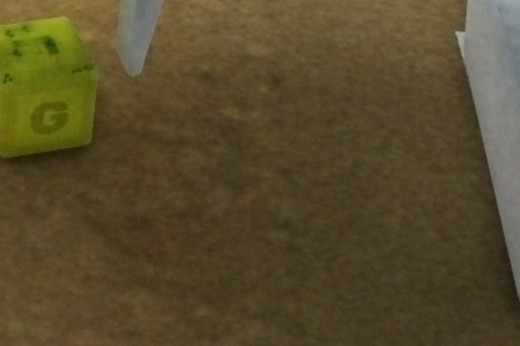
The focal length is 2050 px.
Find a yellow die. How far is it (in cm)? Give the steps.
Location: (50, 84)
Endpoints: (27, 22), (45, 151)
Apparent size = sqrt((45 - 27)**2 + (151 - 22)**2) = 130 px
Actual size ~ 4.9 cm
Depth = focal length * actual size / apparent size = 2050 * 4.9 / 130 = 77.3 cm
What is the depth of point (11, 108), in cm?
74.6
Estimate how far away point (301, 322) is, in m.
0.702
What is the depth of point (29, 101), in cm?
74.7
